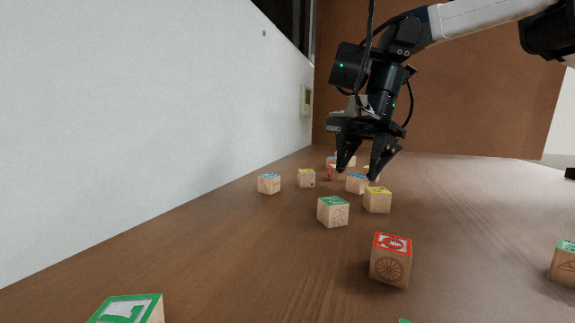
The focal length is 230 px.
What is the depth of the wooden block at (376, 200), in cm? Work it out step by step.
True span ≈ 3.9 cm
Opposite edges: (376, 212), (378, 186)
Span in pixels = √((378 - 376)² + (212 - 186)²) = 26 px
Distance = focal length · true span / span in pixels = 230 · 3.9 / 26 = 34.5 cm
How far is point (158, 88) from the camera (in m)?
0.278
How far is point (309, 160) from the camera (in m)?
0.710
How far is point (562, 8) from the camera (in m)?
0.345
